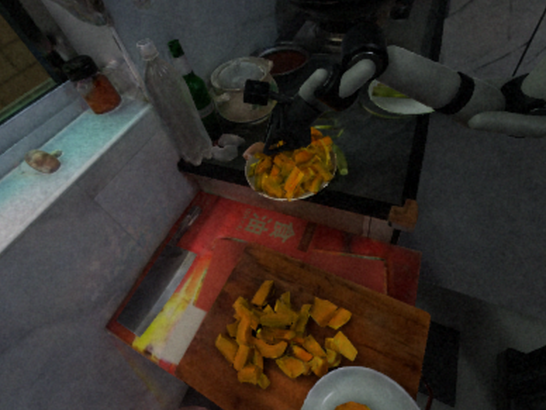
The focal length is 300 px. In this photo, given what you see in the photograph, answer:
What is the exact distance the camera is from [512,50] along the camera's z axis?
1.39 m

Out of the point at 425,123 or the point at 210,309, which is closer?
the point at 210,309

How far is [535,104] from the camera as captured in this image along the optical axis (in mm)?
414

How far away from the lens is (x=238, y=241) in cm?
75.1

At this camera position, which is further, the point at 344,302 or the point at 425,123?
the point at 425,123

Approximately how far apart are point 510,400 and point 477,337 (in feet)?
0.58

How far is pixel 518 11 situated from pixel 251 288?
167.4 cm

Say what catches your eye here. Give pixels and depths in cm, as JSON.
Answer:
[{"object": "pumpkin chunk", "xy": [299, 331], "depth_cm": 57.6}, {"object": "red cardboard box", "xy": [355, 258], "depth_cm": 68.1}, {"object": "wooden cutting board", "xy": [387, 347], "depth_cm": 55.6}]

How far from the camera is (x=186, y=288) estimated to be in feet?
2.31

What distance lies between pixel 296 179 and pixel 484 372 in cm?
79.8

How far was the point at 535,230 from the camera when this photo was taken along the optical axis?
1254 millimetres

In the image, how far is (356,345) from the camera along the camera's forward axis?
56.5 cm

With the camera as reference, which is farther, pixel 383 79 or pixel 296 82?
pixel 296 82

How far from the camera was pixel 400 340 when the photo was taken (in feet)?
1.83

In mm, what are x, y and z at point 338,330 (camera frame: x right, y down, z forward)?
(125, 232, 584)

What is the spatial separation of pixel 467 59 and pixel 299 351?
1.71m

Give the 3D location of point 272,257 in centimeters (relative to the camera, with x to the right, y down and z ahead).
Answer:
(0.0, 11.4, 69.0)

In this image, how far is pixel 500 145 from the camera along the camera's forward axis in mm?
1529
